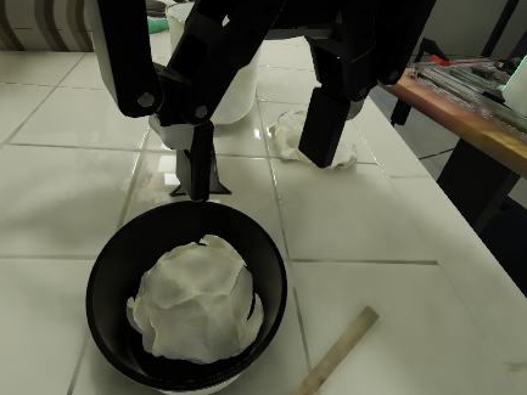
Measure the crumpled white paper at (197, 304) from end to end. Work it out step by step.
Real size ≈ 6.0 cm
Opposite edges: (141, 333), (251, 278)
Apparent size = √((251 - 141)² + (333 - 278)²) = 123 px
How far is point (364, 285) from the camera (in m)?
0.21
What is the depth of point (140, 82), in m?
0.10
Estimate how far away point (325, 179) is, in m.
0.29
